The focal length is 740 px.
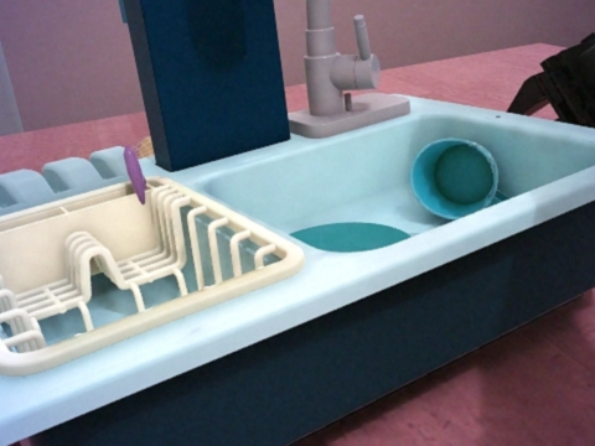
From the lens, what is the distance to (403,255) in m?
0.33

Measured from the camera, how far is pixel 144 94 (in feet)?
1.62

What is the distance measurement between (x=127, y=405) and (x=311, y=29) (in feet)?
1.07

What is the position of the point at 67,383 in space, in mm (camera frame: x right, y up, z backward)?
(-81, -56, -263)

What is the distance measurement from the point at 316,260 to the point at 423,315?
6.6cm

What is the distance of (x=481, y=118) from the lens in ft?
1.72

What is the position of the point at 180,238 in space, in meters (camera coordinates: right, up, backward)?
(-0.066, -0.009, -0.423)

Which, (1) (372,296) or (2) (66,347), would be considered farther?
(1) (372,296)

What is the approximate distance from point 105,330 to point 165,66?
0.760ft

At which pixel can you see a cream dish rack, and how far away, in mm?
(56, 278), 425 mm

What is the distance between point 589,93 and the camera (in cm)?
61.6

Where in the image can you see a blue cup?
(451, 183)

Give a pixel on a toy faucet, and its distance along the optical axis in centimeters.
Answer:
(341, 119), 52.7 centimeters

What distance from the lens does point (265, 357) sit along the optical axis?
31.6 cm

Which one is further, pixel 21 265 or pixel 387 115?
pixel 387 115

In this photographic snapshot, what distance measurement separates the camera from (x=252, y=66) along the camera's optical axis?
19.72 inches

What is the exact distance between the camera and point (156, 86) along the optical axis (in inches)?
18.50

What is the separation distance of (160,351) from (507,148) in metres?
0.31

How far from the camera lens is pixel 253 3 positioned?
0.49 meters

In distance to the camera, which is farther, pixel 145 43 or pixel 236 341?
pixel 145 43
